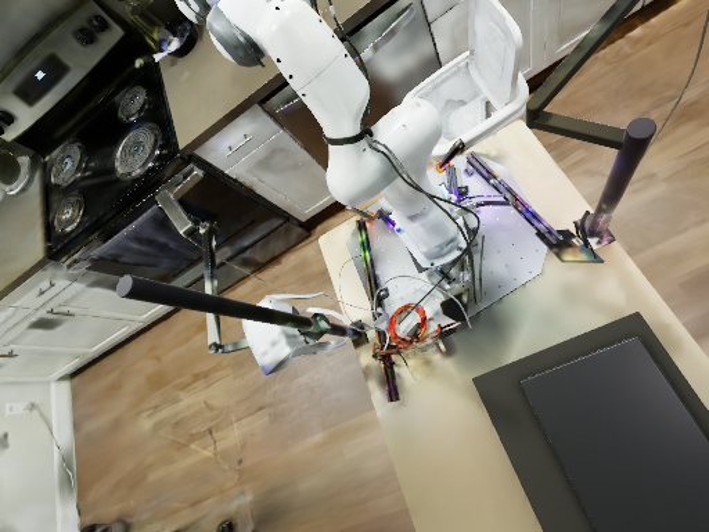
Q: the depth at the cabinet door seen at column 290, row 173 in feet? Just the number.
A: 5.4
Q: Range to point column 320, row 121 in feet? Just the number.
A: 2.2
Q: What's the extra depth of point column 589, row 110 beyond the drawer seen at column 227, row 146 in feet? Just the number.
A: 0.9
Q: how far apart point column 57, row 266 and the drawer seen at column 227, row 146
Give it in feet. Just the number.
A: 3.2
